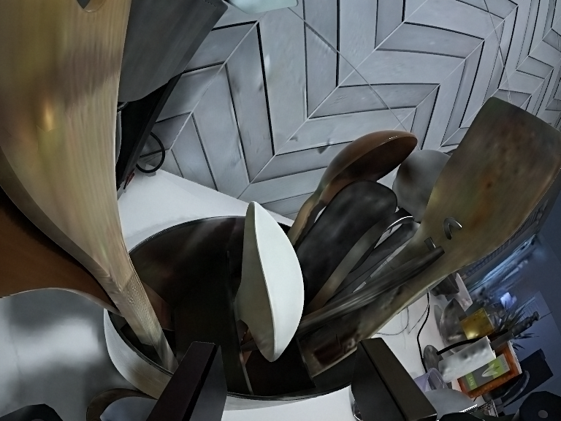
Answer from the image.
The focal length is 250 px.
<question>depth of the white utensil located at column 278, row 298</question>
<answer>89 millimeters</answer>
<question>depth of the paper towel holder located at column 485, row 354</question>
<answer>413 millimeters</answer>
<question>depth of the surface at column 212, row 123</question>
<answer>330 millimeters</answer>
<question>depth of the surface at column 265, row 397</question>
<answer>85 millimeters</answer>
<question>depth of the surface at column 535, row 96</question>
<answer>396 millimeters</answer>
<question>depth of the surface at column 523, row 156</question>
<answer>87 millimeters</answer>
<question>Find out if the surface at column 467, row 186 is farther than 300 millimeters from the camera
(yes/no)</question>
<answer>no</answer>
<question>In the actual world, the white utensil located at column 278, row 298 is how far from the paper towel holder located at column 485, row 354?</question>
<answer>698 millimeters</answer>
